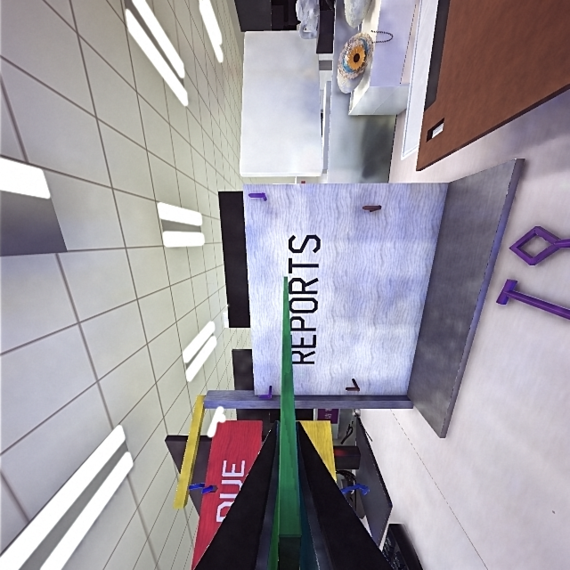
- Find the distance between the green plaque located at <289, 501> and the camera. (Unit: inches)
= 1.6
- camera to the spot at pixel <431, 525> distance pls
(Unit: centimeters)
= 32.8
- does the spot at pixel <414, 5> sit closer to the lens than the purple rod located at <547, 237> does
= No
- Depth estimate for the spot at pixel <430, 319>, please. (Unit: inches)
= 12.4
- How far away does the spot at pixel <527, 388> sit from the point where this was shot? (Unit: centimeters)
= 19.7
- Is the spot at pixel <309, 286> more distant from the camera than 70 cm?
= No
